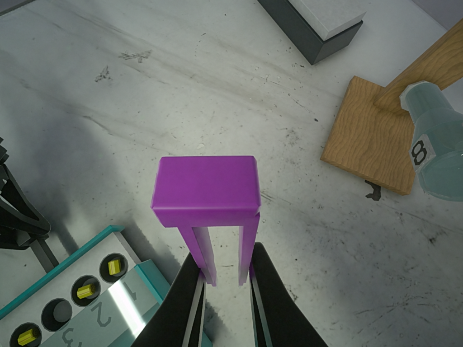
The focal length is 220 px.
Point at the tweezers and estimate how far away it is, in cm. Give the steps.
Position in the image: (185, 185)
Edge pixels: (160, 222), (259, 222)
Apparent size = 259 - 160 = 99 px
Physical size ≈ 2.0 cm
Depth = focal length × physical size / apparent size = 220 × 2.0 / 99 = 4.4 cm
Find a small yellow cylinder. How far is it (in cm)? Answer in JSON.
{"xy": [84, 292], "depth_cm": 21.7}
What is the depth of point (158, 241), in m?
0.259
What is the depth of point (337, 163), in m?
0.273
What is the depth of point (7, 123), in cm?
29.0
